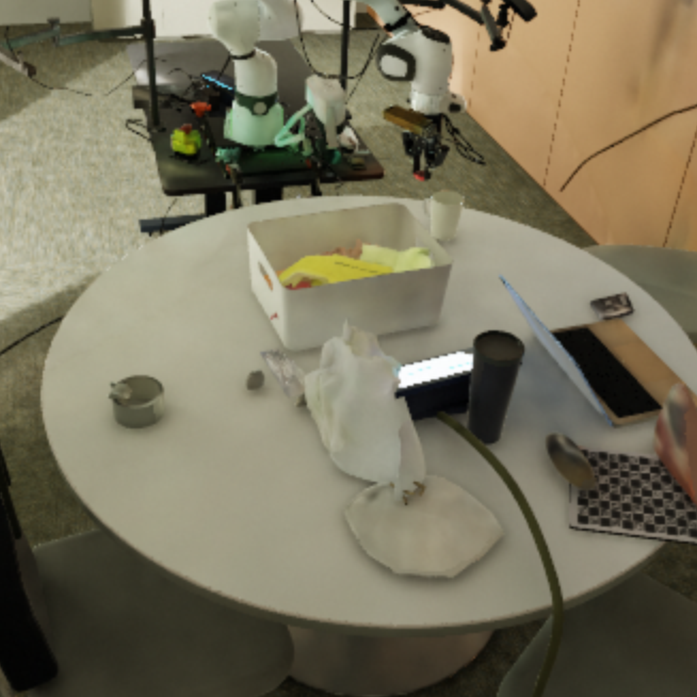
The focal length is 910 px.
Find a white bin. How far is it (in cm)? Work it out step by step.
Location: (427, 295)
Edges: (251, 289), (453, 261)
Size in pixels = sqrt((453 - 251)^2 + (289 - 261)^2) = 204 px
True size ≈ 45.4 cm
Depth = focal length * true size / size in pixels = 910 * 45.4 / 204 = 202.5 cm
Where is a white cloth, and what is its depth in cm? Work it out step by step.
Location: (363, 401)
Edges: (341, 336), (379, 483)
Size in pixels = sqrt((379 - 341)^2 + (483 - 336)^2) = 152 px
True size ≈ 29.2 cm
Depth = focal length * true size / size in pixels = 910 * 29.2 / 152 = 174.8 cm
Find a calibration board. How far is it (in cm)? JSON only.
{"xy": [617, 497], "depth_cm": 159.8}
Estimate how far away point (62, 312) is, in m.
3.174
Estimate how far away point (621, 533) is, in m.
1.532
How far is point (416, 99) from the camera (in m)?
2.109
